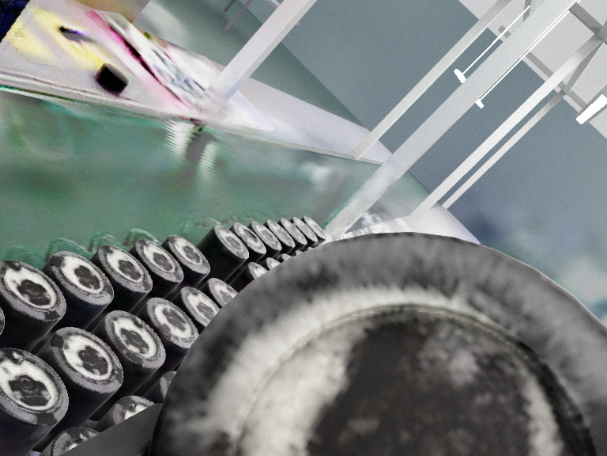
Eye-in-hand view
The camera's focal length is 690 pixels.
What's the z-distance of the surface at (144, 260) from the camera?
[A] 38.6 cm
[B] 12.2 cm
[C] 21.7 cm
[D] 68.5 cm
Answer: [D]
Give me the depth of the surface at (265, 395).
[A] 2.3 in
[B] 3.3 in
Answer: [B]
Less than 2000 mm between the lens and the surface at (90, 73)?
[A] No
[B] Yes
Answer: [B]
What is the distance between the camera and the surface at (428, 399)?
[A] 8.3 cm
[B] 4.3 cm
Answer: [A]
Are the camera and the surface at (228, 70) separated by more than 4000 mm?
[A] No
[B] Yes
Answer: [A]
